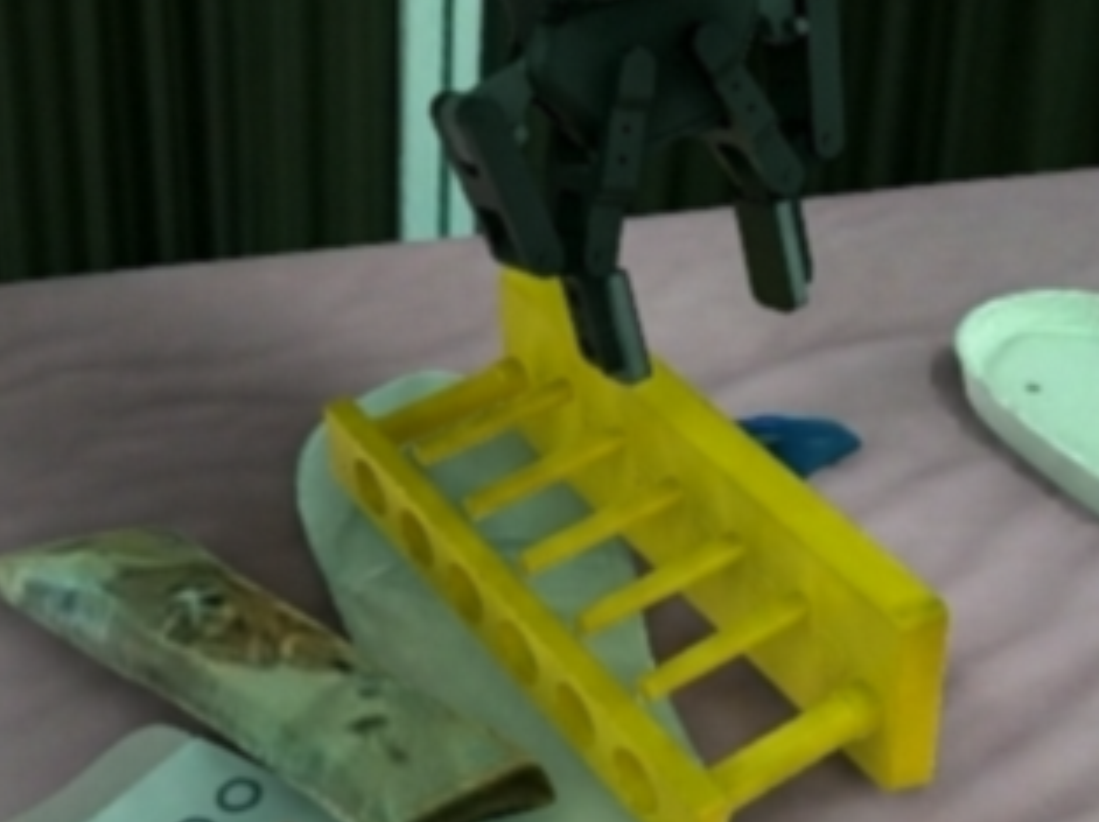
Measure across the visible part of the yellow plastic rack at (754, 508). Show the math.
Physical size ≈ 10.7 cm
Edge pixels: (522, 688), (778, 461)
Size in the image = √((778 - 522)² + (688 - 461)²) = 342 px
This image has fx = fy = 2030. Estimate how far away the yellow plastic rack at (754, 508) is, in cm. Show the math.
Distance = focal length · physical size / size in the image = 2030 · 10.7 / 342 = 63.5 cm
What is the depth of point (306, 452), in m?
0.76
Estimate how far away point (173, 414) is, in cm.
79.3
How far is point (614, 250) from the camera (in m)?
0.61
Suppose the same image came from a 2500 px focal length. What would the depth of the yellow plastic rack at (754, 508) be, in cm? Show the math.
Distance = focal length · physical size / size in the image = 2500 · 10.7 / 342 = 78.2 cm
